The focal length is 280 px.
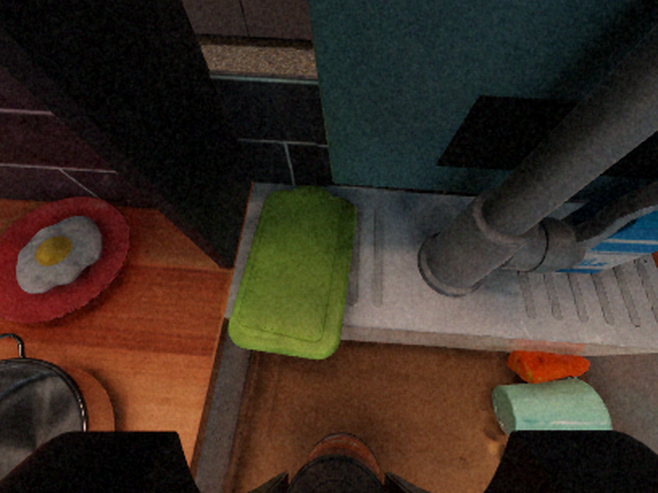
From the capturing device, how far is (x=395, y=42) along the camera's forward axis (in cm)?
8.9

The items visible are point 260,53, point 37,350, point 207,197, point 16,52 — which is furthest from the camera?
point 260,53

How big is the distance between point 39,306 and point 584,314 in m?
0.372

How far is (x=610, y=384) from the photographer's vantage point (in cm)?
23.8

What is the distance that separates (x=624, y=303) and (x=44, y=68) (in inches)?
12.71

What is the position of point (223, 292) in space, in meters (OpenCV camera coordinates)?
(-0.076, 0.033, 0.203)

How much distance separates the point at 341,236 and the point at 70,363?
0.197 m

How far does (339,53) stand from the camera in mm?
95

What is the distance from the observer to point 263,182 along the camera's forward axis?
24.1 cm

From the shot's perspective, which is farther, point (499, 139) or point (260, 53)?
point (260, 53)

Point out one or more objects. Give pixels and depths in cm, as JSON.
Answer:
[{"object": "tap spout", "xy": [570, 158], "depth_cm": 9.4}, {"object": "red plate", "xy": [116, 245], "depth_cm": 20.7}, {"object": "orange carrot", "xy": [542, 371], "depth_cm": 22.6}, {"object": "green tray", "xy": [304, 258], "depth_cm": 20.2}]

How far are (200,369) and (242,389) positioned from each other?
3.31 inches

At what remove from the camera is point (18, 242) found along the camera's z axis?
20.9 centimetres

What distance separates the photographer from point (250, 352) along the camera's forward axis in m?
0.266

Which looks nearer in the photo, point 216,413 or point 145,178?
point 145,178

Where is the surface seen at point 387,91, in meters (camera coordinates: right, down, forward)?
(0.023, -0.060, 0.108)

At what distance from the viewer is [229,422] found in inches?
8.81

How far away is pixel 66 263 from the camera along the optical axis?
19.7 cm
